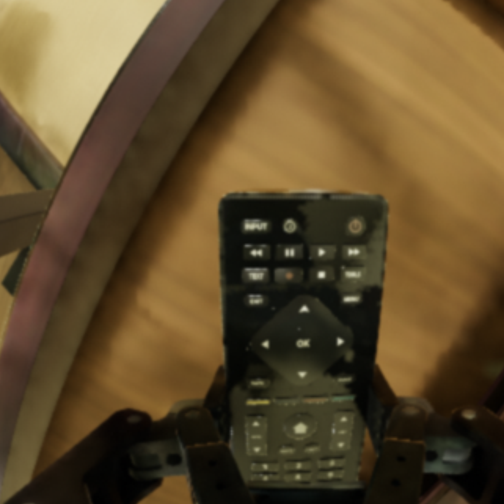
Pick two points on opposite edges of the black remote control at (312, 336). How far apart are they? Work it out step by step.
Real span ≈ 5.4 cm
Edges: (223, 336), (378, 336)
Span in the image = 378 - 223 = 155 px
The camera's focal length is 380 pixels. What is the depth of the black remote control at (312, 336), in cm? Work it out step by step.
Depth = focal length · real span / span in the image = 380 · 5.4 / 155 = 13.2 cm
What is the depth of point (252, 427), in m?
0.13
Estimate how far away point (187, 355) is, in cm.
24.7
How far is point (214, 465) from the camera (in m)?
0.08
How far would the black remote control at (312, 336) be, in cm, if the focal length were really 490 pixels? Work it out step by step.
Depth = focal length · real span / span in the image = 490 · 5.4 / 155 = 17.1 cm
